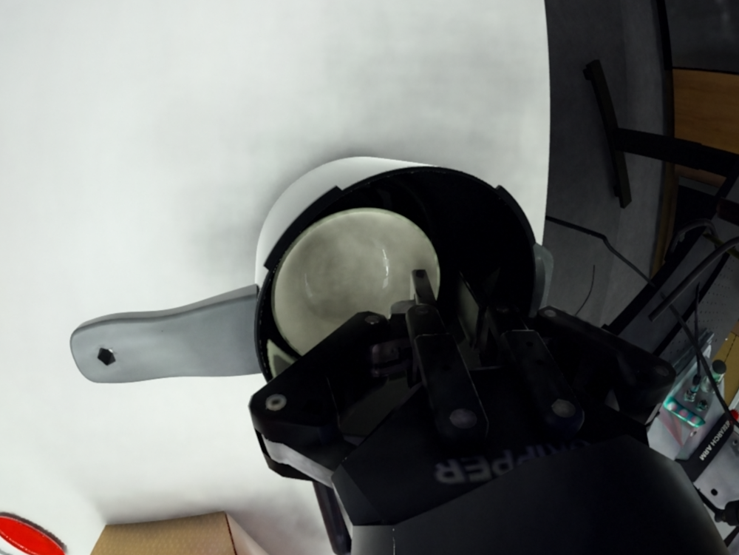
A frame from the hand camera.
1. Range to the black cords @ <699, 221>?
That's 33.1 cm.
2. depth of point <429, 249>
Approximately 16.7 cm.
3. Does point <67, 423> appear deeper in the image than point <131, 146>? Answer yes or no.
Yes.
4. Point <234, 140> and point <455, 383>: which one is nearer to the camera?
I'd say point <455, 383>.
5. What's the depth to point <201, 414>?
Its depth is about 20.8 cm.
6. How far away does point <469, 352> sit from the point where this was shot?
About 17.2 cm.
